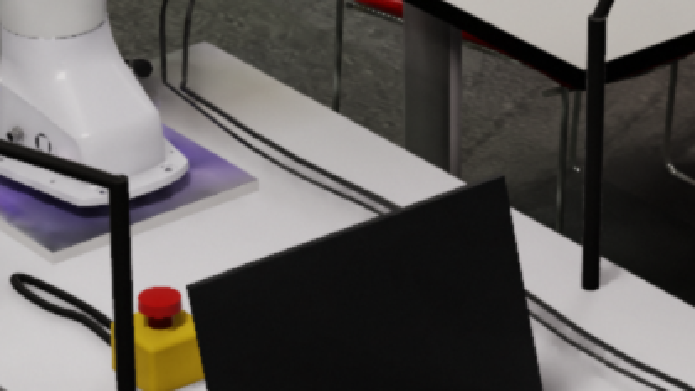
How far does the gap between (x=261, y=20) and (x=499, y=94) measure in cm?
46.8

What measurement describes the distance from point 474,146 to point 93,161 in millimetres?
1912

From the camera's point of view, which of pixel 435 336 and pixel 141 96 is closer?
pixel 435 336

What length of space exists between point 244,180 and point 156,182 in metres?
0.10

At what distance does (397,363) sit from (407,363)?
0.01 meters

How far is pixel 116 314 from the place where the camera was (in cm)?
320.7

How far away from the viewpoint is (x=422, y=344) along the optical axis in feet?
10.61

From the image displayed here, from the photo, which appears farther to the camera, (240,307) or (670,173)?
(670,173)

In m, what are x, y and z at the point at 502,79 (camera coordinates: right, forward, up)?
(0.242, 5.738, 0.180)

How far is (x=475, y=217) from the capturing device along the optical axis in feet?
10.68

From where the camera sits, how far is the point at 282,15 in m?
5.96

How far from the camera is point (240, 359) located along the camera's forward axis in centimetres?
312.4

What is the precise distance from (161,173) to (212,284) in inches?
24.37

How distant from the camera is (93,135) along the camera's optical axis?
3.67m

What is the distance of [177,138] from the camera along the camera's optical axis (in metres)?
3.84

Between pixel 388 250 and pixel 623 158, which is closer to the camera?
pixel 388 250

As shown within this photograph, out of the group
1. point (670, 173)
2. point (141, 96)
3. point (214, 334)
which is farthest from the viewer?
point (670, 173)

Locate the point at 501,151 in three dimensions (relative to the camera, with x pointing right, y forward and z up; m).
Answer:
(0.230, 5.514, 0.065)

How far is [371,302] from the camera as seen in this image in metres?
3.20

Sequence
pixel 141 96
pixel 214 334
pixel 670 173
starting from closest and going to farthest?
1. pixel 214 334
2. pixel 141 96
3. pixel 670 173

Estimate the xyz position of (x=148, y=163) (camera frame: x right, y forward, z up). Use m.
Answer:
(-0.200, 3.706, 0.032)

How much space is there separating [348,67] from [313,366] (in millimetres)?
2636

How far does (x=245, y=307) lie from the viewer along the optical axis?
10.242 feet
